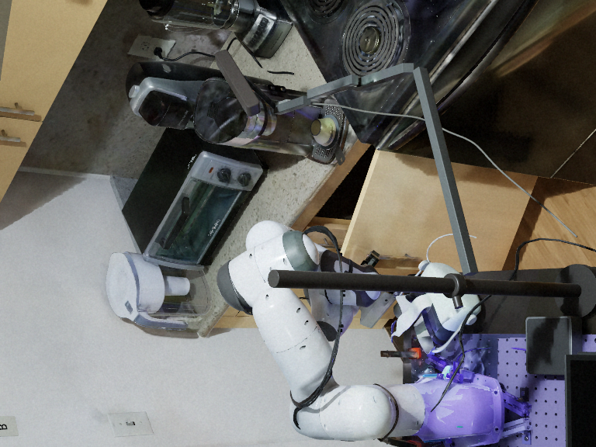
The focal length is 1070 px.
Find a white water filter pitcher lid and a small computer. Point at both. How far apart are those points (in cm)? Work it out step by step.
White water filter pitcher lid: at (125, 305), depth ~ 289.9 cm
Small computer: at (566, 330), depth ~ 215.7 cm
Offset across the image ~ 100.7 cm
Depth offset = 289.9 - 215.7 = 74.2 cm
Total distance = sqrt(offset across the image**2 + depth offset**2) = sqrt(100.7**2 + 74.2**2) = 125.1 cm
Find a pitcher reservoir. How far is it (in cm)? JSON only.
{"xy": [146, 278], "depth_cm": 289.5}
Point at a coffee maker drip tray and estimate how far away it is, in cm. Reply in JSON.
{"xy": [325, 154], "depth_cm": 265.6}
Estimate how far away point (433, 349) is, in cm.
239.7
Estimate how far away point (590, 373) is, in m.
1.851
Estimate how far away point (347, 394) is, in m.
2.117
